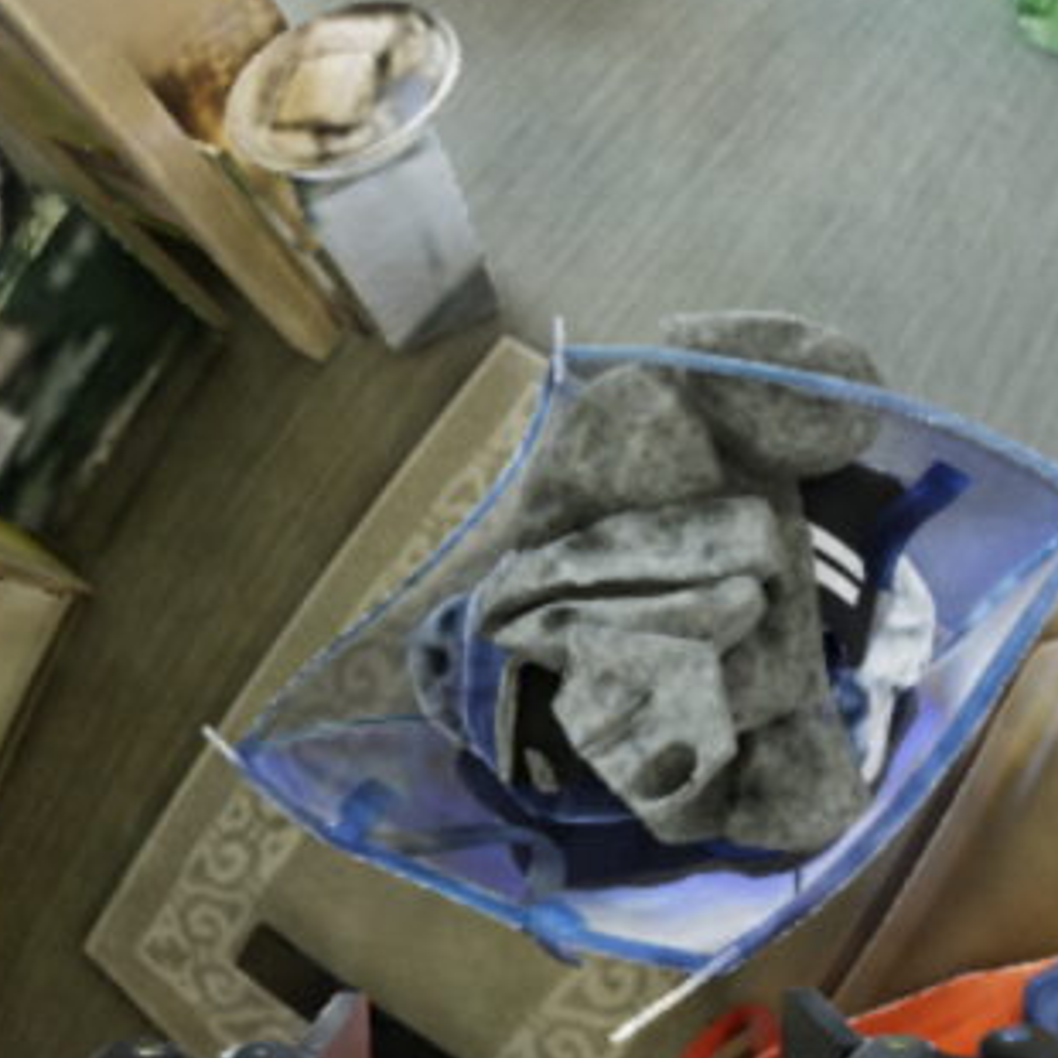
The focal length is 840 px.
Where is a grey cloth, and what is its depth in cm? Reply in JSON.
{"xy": [602, 609], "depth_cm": 42.9}
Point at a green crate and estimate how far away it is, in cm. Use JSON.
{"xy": [97, 360], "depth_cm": 92.9}
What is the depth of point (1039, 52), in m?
1.049
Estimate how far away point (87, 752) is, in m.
1.085
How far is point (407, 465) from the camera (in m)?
1.069
